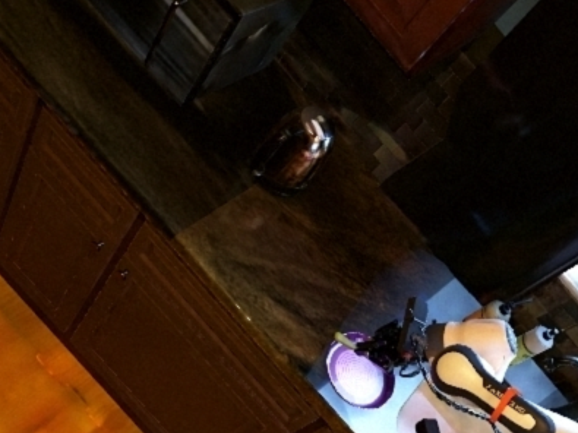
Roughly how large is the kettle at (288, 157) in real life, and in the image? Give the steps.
Actual size ≈ 23.4 cm
Edges: (264, 188), (325, 112)
Apparent size = √((325 − 264)² + (188 − 112)²) = 97 px
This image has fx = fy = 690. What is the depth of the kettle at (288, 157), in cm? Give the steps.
Depth = focal length × actual size ÷ apparent size = 690 × 23.4 ÷ 97 = 166.5 cm
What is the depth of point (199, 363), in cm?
171.2
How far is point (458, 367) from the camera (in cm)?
128.1
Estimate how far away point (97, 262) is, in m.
1.719
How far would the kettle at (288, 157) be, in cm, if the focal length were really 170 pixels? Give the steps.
Depth = focal length × actual size ÷ apparent size = 170 × 23.4 ÷ 97 = 41.0 cm
